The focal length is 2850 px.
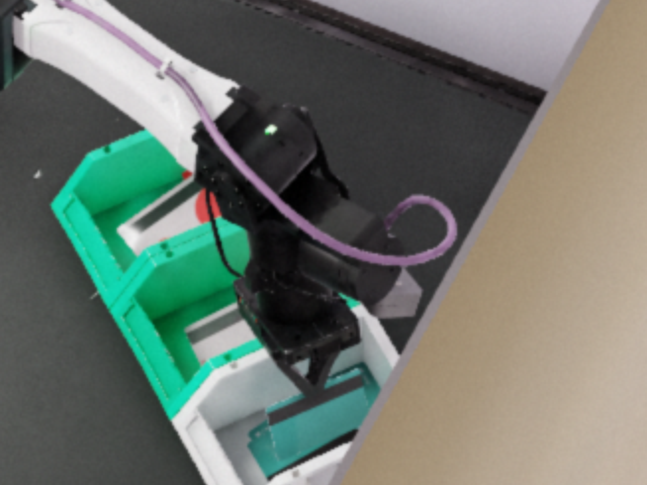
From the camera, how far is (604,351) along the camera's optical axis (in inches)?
73.30

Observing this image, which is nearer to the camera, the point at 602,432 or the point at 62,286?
the point at 602,432

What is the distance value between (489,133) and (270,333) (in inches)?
15.85

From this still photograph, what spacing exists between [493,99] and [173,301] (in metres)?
0.371

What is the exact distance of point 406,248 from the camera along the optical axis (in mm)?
2465

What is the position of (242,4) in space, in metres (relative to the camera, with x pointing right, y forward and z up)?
(-0.074, 2.612, 0.217)

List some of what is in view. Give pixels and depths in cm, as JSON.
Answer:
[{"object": "teal card", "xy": [339, 406], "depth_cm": 232.3}]

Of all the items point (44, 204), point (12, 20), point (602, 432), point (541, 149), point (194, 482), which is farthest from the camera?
point (44, 204)

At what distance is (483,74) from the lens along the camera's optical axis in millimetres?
2622

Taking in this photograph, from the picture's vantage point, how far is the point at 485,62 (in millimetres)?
2632

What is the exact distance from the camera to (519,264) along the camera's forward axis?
1.495 metres

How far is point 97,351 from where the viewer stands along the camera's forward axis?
2413 millimetres

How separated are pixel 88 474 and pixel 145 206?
265 millimetres

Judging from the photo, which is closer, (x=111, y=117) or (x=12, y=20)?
(x=12, y=20)

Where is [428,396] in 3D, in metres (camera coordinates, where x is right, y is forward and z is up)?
(0.052, 1.409, -0.076)

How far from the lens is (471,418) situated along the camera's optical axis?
1533 millimetres

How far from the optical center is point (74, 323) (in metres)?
2.428
